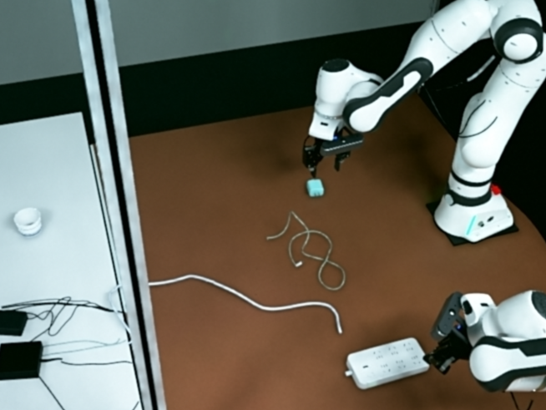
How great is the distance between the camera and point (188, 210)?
219.5cm

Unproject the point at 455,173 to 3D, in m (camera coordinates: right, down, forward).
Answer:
(0.499, -0.087, 2.025)

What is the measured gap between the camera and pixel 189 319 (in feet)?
6.225

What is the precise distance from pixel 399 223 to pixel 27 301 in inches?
42.16

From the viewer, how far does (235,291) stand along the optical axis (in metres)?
1.945

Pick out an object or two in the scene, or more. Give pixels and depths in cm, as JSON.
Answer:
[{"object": "white power strip", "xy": [406, 363], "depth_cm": 178.6}]

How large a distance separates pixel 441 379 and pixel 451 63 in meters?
1.115

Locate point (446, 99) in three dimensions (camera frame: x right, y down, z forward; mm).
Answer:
(587, -357, 2507)

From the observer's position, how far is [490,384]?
1322 millimetres

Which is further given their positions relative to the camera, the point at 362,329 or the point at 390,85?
the point at 362,329

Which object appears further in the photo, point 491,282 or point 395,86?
point 491,282

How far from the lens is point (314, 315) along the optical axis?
1.918 metres

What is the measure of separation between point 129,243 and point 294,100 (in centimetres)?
293.2

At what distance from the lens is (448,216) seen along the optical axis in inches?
83.27

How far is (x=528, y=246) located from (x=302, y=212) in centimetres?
64.9

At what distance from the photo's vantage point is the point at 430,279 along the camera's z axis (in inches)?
79.43

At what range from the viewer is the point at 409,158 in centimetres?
239.4

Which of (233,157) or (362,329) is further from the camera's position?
(233,157)
